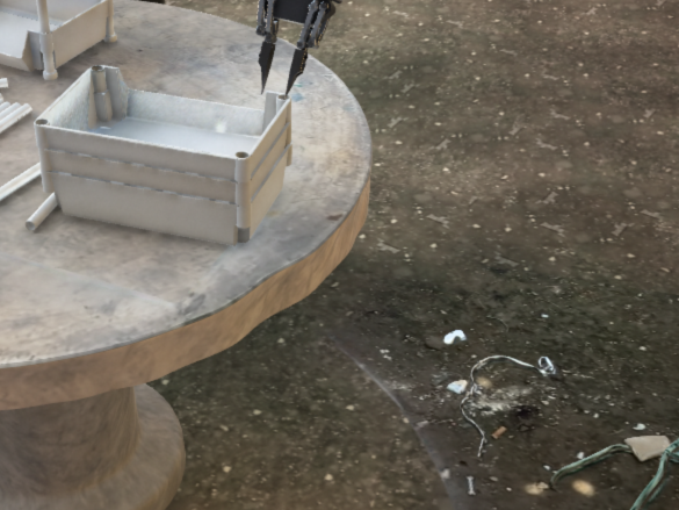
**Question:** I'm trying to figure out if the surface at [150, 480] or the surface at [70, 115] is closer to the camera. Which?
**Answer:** The surface at [70, 115], I think.

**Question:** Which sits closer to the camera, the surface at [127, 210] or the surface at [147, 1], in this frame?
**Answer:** The surface at [127, 210] is the nearer one.

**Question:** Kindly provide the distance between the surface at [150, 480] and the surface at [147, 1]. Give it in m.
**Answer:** My estimate is 0.83 metres.

